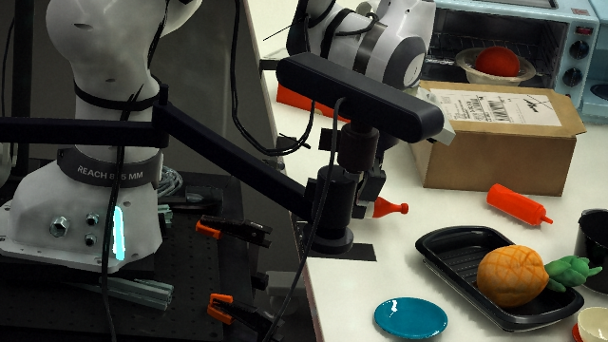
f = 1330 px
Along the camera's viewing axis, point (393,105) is 118 cm out.
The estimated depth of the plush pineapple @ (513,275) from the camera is 183 cm.
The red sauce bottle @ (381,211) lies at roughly 200 cm from the camera.
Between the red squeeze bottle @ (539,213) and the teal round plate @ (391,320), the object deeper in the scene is the red squeeze bottle.
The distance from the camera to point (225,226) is 190 cm.
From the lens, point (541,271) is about 185 cm away.
